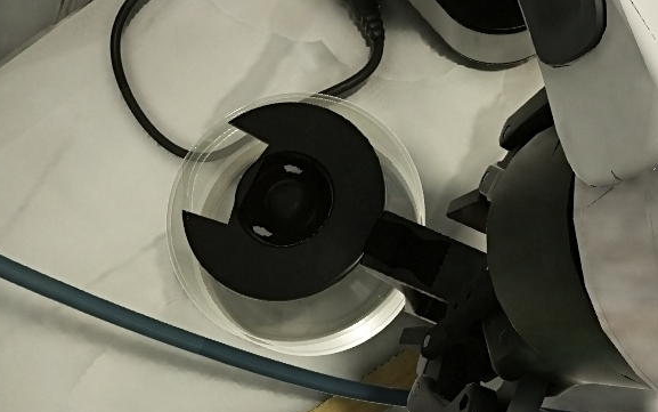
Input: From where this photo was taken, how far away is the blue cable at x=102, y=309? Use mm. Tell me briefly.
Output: The camera is 314 millimetres from the blue cable at x=102, y=309.
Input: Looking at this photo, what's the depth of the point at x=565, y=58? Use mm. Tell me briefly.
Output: I'd estimate 149 millimetres.
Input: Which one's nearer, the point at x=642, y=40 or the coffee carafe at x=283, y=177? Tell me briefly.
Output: The point at x=642, y=40 is in front.
